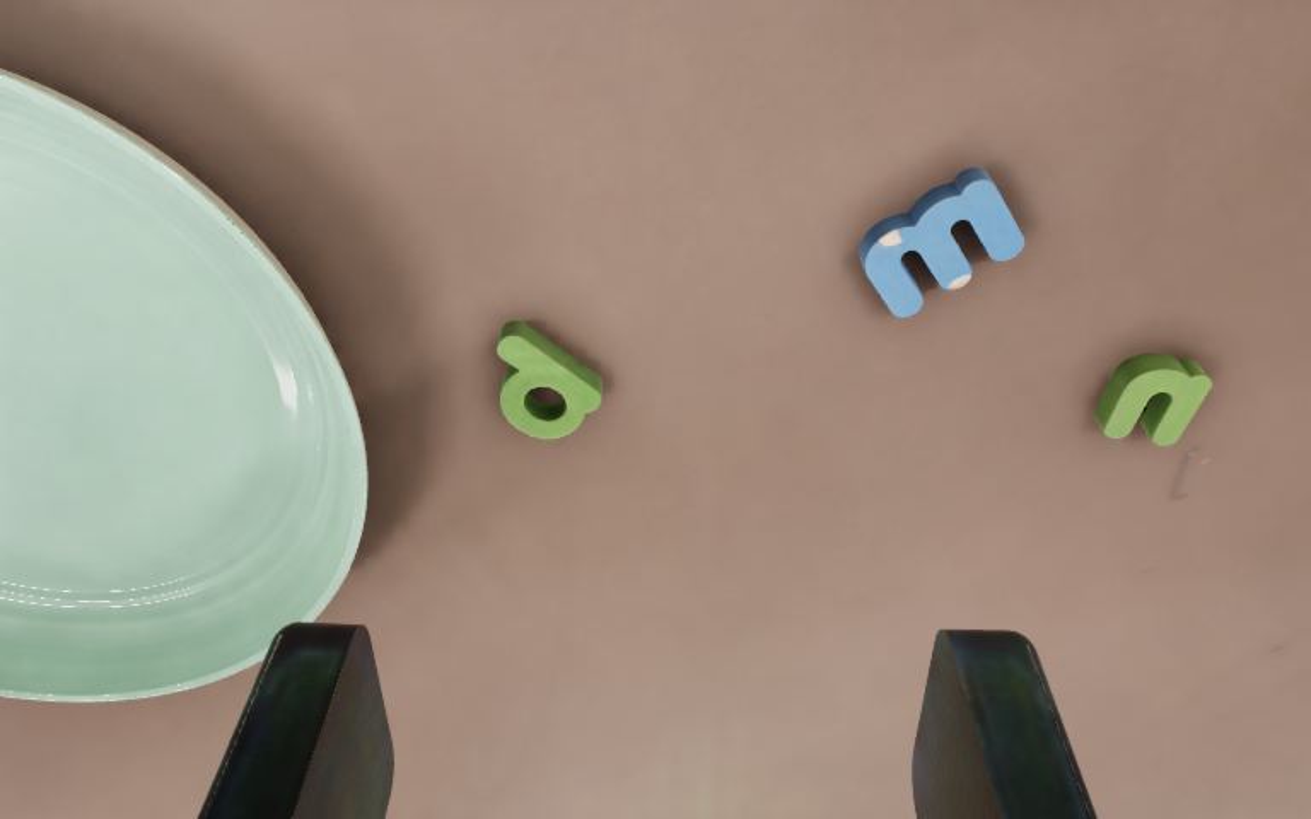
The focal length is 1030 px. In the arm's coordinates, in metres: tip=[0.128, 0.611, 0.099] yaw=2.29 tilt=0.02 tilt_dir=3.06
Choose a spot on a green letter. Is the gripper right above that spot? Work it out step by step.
Green letter: at (528, 354)
Where the gripper would land: (647, 84)
Gap right in the picture ≈ -0.032 m
Gap up in the picture ≈ -0.068 m
Picture right, in the arm's axes = (cos(yaw), sin(yaw)) = (cos(2.29), sin(2.29)) = (-0.659, 0.752)
Picture up, in the arm's axes = (-sin(yaw), cos(yaw)) = (-0.752, -0.659)
Move = gap right × picture right + gap up × picture up = -0.032 × (-0.659, 0.752) + (-0.068) × (-0.752, -0.659) = (0.072, 0.021) m
New position = tip + move = (0.128, 0.611) + (0.072, 0.021) = (0.200, 0.632) m
Length of the move = √(0.072² + 0.021²) = 0.075 m
Lined up (within 0.02 m)? 0.075 ≥ 0.02, so no
